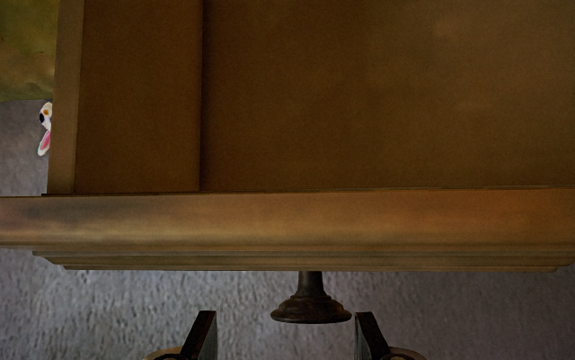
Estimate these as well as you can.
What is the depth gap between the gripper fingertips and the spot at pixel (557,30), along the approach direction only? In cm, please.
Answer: Estimated 6.7 centimeters.
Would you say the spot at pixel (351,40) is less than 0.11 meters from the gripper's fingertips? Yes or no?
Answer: No.
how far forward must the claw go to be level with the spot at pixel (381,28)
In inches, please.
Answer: About 3.1 inches, forward only.
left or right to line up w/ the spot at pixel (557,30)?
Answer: It's right for the spot at pixel (557,30).
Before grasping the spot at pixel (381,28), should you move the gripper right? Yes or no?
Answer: Yes.
